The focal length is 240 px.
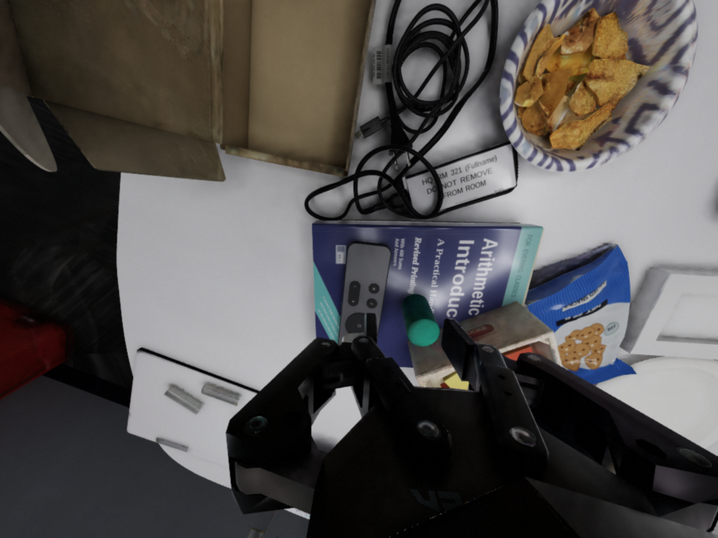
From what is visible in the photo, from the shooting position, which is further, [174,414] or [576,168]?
[174,414]

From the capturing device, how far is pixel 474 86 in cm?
23.0

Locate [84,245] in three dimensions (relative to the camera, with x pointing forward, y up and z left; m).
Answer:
(1.141, 0.113, 1.316)

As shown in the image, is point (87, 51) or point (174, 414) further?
point (174, 414)

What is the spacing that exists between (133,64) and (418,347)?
1.088 feet

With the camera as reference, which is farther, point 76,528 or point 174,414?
point 76,528

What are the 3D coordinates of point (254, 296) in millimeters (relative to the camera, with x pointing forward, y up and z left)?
(334, -39, 147)

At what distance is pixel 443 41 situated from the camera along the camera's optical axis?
0.209m

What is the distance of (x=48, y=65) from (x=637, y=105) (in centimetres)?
43.2

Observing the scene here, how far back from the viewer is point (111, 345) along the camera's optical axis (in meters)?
1.342

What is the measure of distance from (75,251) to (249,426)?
1.736 metres

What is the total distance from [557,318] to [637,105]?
218 mm

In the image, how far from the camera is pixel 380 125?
0.818 feet

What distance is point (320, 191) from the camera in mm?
241

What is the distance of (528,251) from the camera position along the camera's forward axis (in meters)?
0.246

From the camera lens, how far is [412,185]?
0.812 feet

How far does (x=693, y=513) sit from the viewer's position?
6.2 cm
